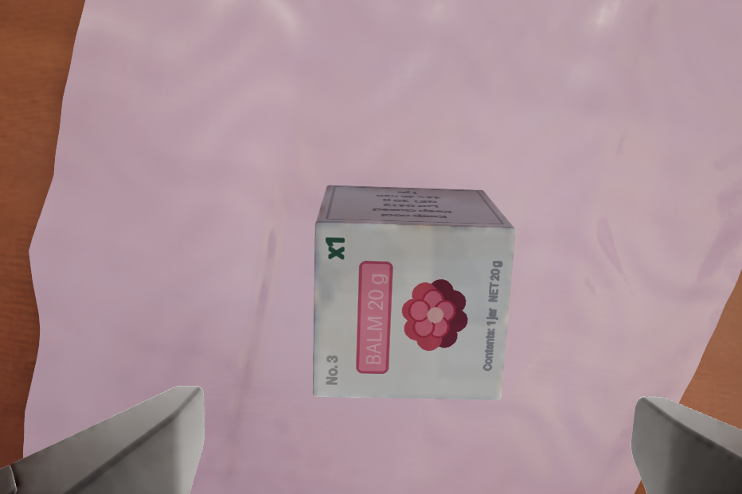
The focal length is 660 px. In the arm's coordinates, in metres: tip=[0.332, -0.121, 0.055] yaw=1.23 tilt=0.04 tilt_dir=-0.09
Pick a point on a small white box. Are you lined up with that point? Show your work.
Small white box: pixel (438, 248)
Going straight down, the gripper lands at: (405, 319)
Gap right in the picture ~ 0.007 m
Gap up in the picture ~ 0.017 m
Picture right, in the arm's axes = (cos(yaw), sin(yaw)) = (cos(1.23), sin(1.23)) = (0.334, 0.942)
Picture up, in the arm's axes = (-sin(yaw), cos(yaw)) = (-0.942, 0.334)
Move = gap right * picture right + gap up * picture up = 0.007 * (0.334, 0.942) + 0.017 * (-0.942, 0.334) = (-0.014, 0.012) m
New position = tip + move = (0.332, -0.121) + (-0.014, 0.012) = (0.318, -0.109) m
Distance to move = sqrt((-0.014)**2 + 0.012**2) = 0.018 m
Lined up (within 0.02 m)? 0.018 < 0.02, so yes
